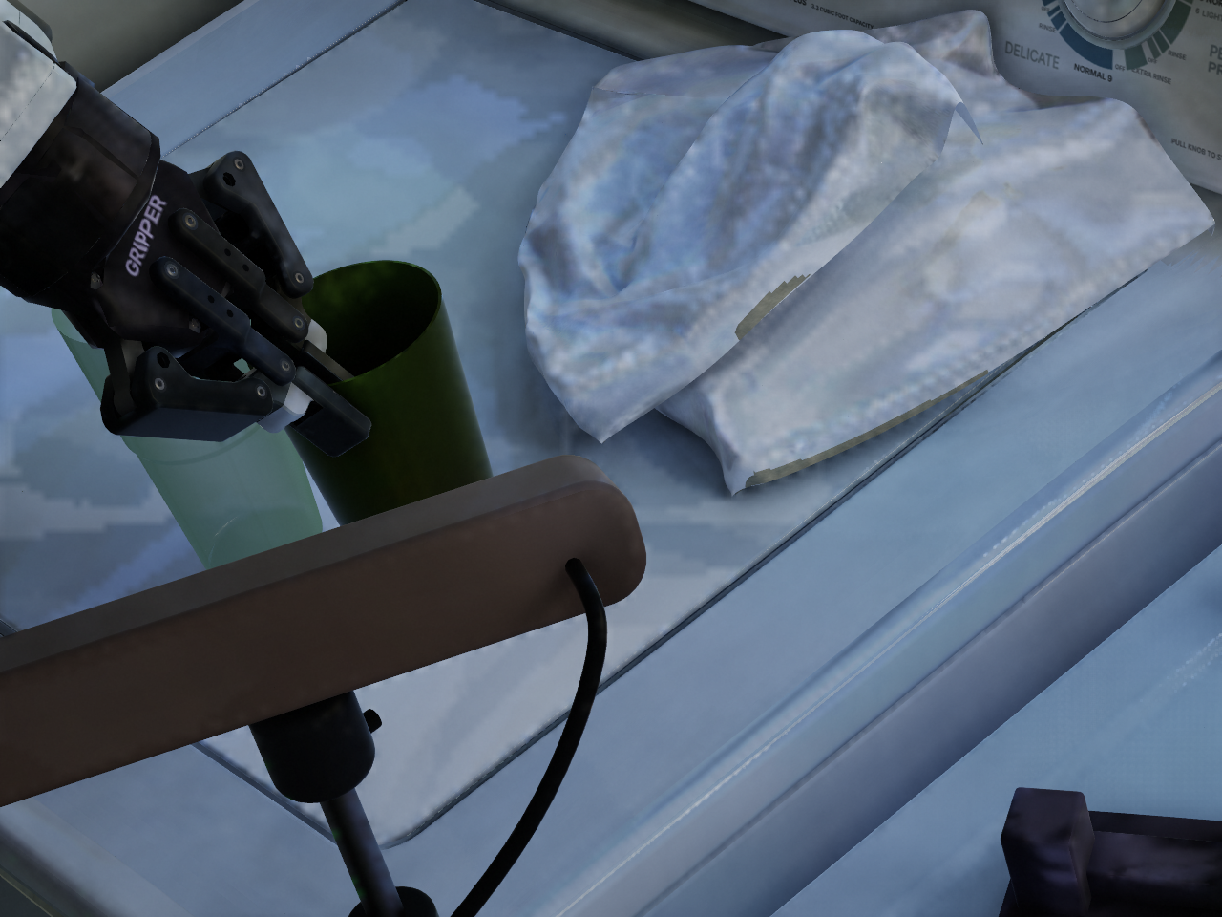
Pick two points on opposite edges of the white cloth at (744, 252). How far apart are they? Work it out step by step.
True span ≈ 25.1 cm
Edges: (539, 370), (1027, 91)
Span in pixels = √((1027 − 539)² + (370 − 91)²) = 562 px
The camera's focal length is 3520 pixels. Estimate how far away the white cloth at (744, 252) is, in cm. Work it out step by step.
Distance from the camera = focal length × true span / span in pixels = 3520 × 25.1 / 562 = 157.2 cm
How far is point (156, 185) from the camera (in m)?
1.258
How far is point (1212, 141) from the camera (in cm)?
148.8
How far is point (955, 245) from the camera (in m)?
1.474
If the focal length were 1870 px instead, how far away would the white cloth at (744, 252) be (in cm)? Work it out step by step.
Distance from the camera = focal length × true span / span in pixels = 1870 × 25.1 / 562 = 83.5 cm
